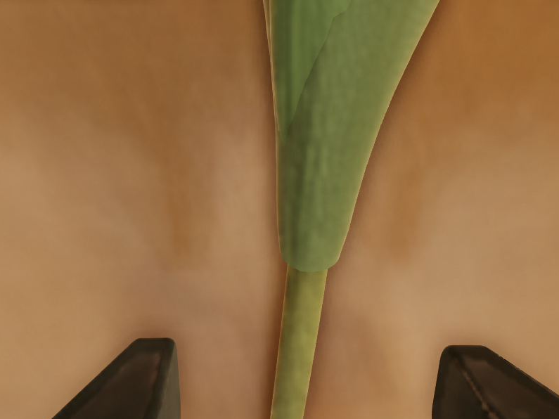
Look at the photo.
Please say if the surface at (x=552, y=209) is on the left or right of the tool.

right

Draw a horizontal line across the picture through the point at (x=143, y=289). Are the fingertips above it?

no

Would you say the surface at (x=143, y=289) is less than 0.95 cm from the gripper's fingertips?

no

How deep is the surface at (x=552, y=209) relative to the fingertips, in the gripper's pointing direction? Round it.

about 1 cm

